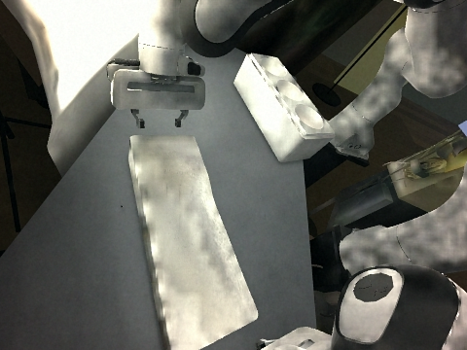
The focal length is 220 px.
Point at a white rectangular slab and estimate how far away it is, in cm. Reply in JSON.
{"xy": [197, 281], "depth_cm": 35.2}
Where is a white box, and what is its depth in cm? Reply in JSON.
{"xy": [278, 108], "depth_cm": 67.4}
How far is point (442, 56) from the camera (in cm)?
53.4
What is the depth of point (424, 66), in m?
0.56
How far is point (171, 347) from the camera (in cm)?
29.7
